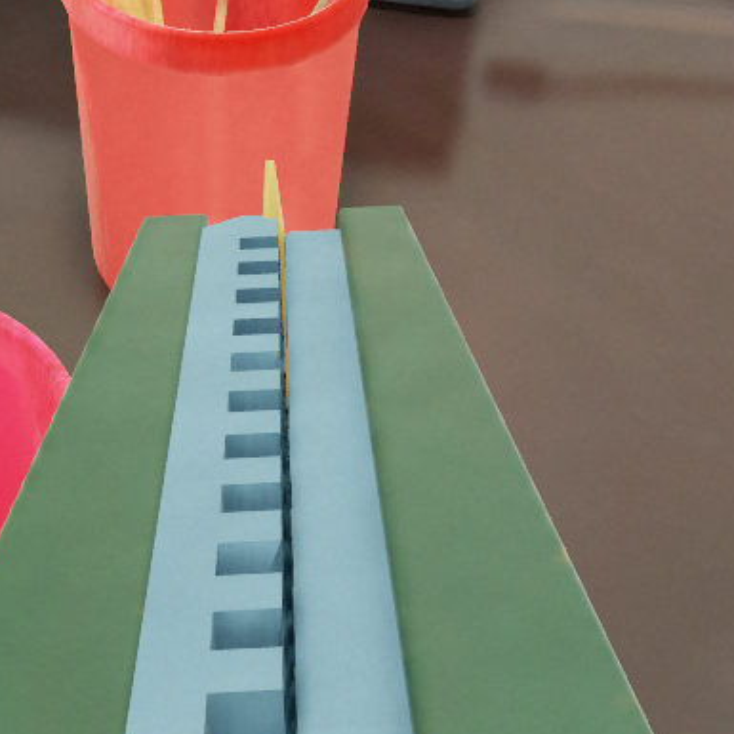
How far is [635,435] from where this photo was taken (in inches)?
10.32

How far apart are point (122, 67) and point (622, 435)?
108mm

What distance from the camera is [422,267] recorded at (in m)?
0.070

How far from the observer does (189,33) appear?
216mm

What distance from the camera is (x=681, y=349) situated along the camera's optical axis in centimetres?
27.7

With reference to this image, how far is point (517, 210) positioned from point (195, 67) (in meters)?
0.098

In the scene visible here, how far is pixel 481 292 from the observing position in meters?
0.282

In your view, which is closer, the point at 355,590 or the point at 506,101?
the point at 355,590

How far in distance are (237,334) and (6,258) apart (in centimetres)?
22.3

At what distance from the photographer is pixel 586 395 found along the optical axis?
267 mm

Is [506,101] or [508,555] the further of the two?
[506,101]

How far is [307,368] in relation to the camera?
0.061 m

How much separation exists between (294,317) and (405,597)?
26mm

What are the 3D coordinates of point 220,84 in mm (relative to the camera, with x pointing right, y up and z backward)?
(-23, 43, -224)

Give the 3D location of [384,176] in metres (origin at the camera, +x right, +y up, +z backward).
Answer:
(0.004, 0.039, -0.302)

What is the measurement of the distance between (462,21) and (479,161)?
49 millimetres

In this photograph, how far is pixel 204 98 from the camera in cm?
22.6

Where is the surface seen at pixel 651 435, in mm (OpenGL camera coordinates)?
(50, -12, -262)

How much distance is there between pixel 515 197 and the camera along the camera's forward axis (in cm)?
30.1

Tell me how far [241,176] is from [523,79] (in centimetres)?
10.9

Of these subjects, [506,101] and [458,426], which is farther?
[506,101]
